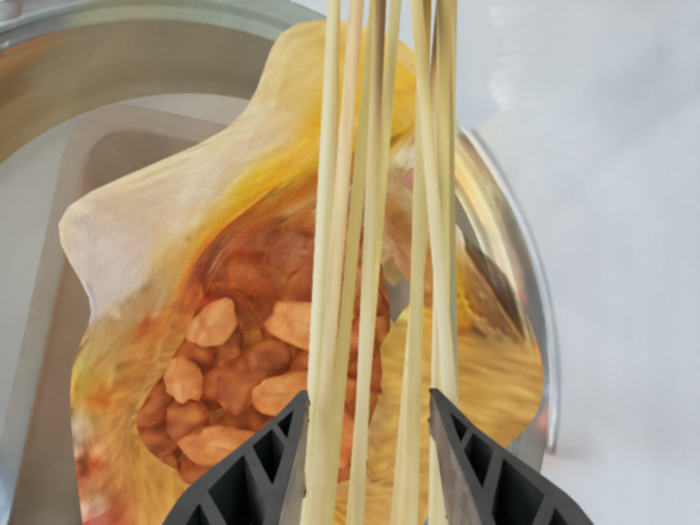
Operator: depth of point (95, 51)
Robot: 0.327 m
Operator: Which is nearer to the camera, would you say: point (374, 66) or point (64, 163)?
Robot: point (374, 66)
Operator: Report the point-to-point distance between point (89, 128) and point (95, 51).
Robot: 0.058 m
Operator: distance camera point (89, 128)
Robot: 0.298 m
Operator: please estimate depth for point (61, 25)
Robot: 0.303 m
